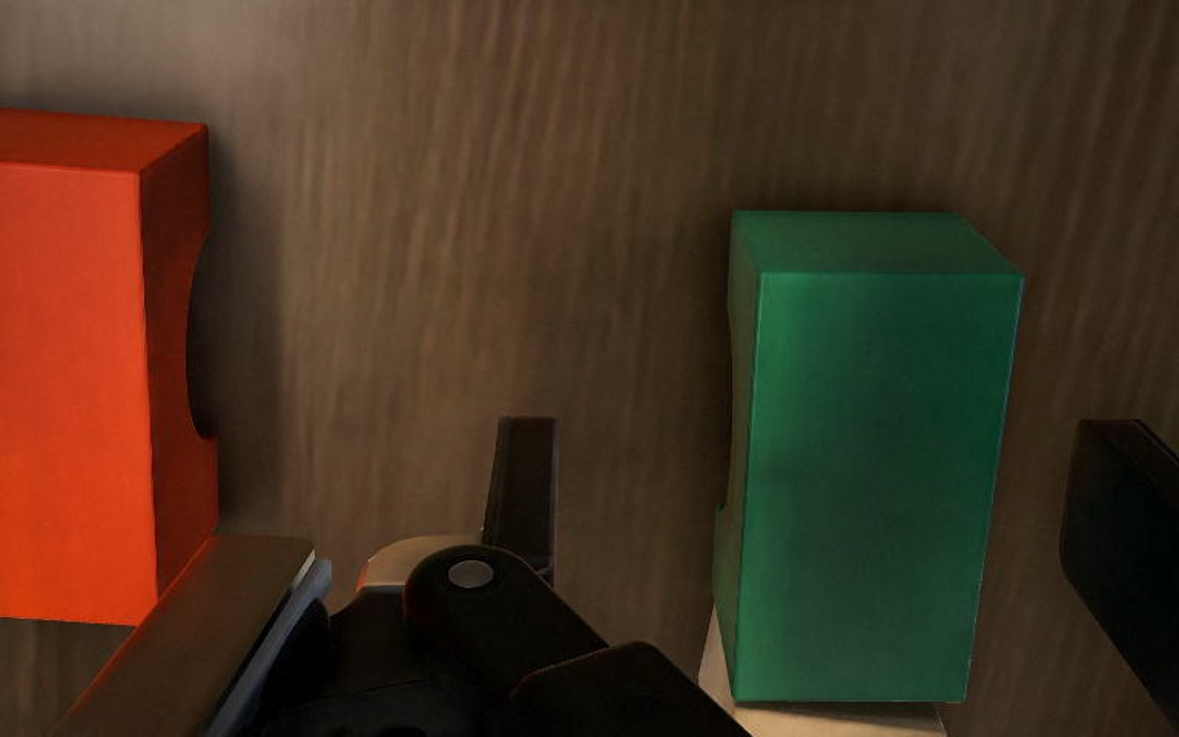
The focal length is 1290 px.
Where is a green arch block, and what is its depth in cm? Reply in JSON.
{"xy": [849, 461], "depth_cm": 15.7}
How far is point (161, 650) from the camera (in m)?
0.099
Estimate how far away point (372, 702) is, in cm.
11.1
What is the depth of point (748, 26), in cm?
16.7
